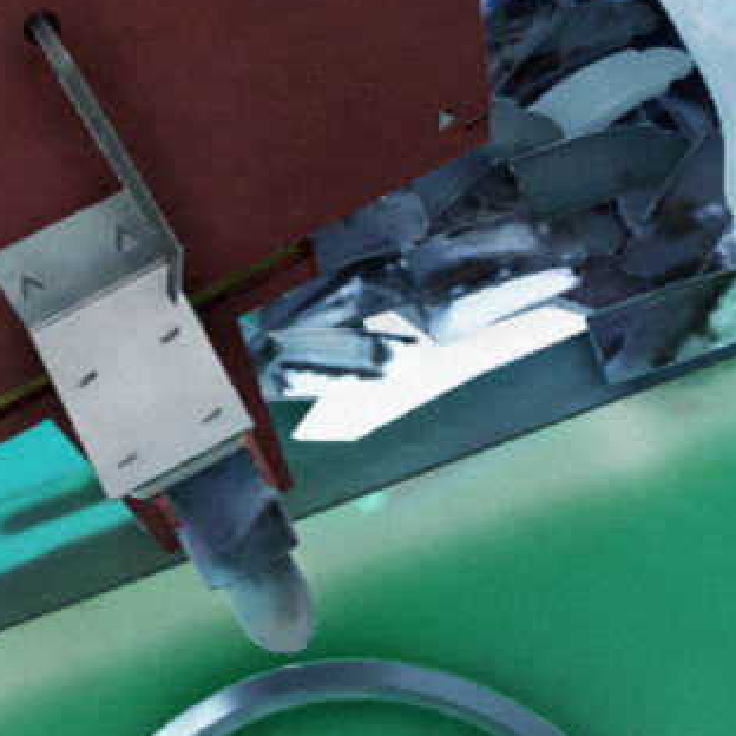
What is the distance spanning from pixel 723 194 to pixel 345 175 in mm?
219

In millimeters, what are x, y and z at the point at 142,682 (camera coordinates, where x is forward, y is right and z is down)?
(329, -75, 105)

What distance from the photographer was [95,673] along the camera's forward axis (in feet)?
1.087

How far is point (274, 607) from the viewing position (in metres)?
0.251

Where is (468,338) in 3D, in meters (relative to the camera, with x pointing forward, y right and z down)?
(0.367, 0.034, -0.011)

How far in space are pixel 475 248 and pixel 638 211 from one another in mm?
63

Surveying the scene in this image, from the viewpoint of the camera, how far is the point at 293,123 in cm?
17.1

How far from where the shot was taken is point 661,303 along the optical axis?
356 mm

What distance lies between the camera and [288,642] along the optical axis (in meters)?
0.252

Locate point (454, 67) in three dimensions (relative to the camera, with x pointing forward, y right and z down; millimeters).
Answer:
(180, 14, -53)

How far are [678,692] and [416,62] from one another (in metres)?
0.225

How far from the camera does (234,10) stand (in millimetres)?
152

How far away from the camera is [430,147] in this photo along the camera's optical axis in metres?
0.190

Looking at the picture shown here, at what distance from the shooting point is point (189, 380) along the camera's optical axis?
16.8 centimetres

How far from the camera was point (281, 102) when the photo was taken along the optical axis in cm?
16.7
